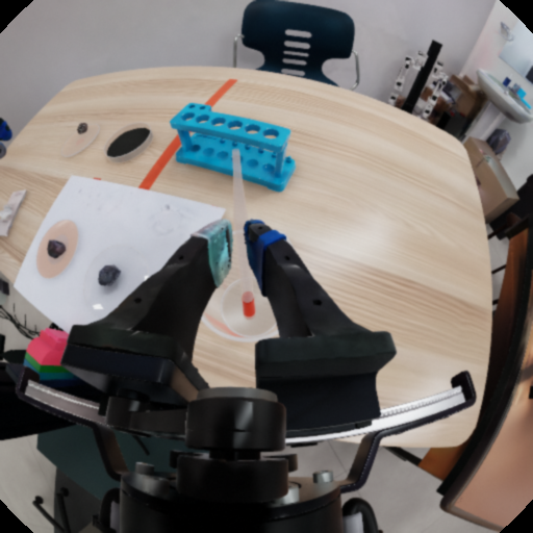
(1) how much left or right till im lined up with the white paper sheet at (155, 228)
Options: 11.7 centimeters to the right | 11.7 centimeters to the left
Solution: 11.7 centimeters to the left
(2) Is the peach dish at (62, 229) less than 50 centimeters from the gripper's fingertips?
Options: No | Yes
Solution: Yes
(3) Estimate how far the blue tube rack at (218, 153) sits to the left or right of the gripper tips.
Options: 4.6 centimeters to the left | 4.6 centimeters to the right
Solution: 4.6 centimeters to the left
